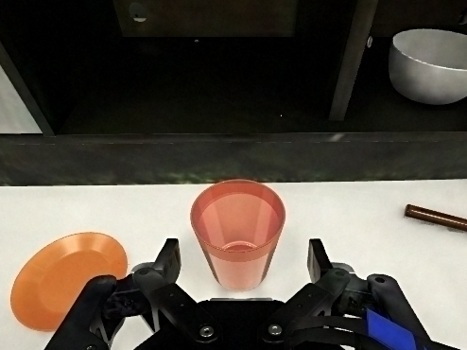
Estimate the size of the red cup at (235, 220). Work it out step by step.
Physical size: about 9.4 cm
Edges: (215, 279), (250, 180)
Size in the image = sqrt((250 - 215)^2 + (279 - 180)^2) = 105 px
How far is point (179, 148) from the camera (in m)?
0.327
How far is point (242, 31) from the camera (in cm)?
47.5
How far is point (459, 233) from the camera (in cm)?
32.4
